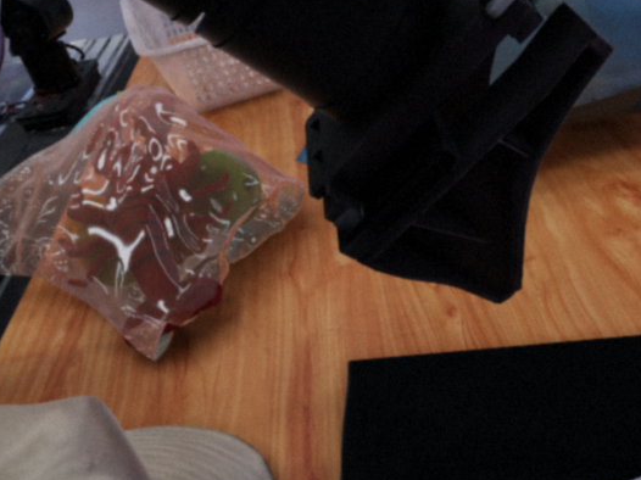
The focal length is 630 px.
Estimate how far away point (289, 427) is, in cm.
41.4
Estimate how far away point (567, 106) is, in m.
0.181
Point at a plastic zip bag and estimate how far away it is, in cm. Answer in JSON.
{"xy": [148, 180], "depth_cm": 51.4}
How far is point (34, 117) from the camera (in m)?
0.863
